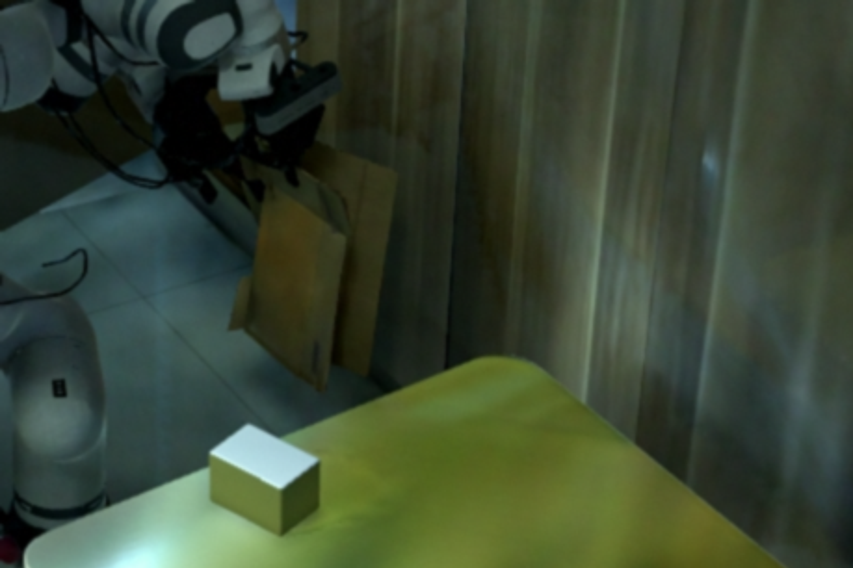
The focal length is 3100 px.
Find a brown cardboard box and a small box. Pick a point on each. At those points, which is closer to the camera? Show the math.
Brown cardboard box: at (337, 236), depth ≈ 389.3 cm
Small box: at (287, 476), depth ≈ 325.5 cm
Comparison: 325.5 < 389.3
Answer: small box
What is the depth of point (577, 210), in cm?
369.5
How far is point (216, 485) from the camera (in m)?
3.30
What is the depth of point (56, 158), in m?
4.45
